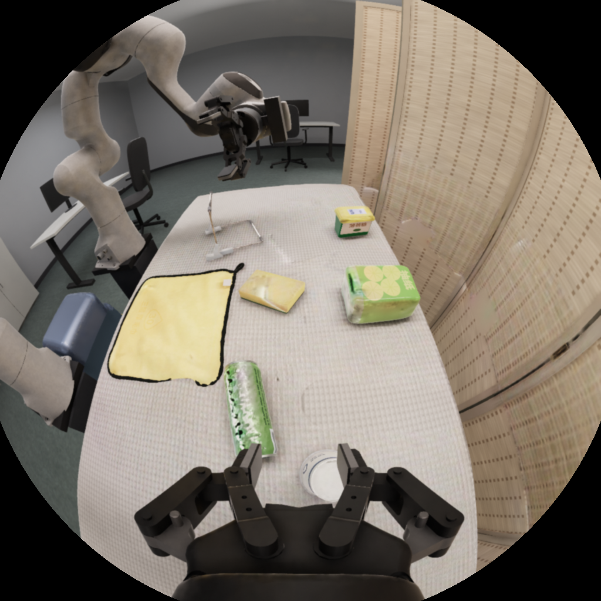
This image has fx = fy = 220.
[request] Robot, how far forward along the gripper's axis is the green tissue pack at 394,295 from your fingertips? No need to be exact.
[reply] Approximately 21 centimetres.
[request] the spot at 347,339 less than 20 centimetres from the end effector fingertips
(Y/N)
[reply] N
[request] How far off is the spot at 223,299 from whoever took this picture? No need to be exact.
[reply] 45 centimetres, roughly.
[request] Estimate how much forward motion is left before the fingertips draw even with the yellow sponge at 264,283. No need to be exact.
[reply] Around 28 centimetres to go.
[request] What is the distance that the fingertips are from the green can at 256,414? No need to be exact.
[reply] Roughly 14 centimetres.
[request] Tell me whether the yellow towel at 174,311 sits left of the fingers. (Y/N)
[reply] Y
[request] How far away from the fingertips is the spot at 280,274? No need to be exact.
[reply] approx 40 centimetres
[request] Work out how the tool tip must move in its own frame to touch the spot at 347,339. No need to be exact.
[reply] The gripper should go 8 centimetres right, 8 centimetres up and 24 centimetres forward.
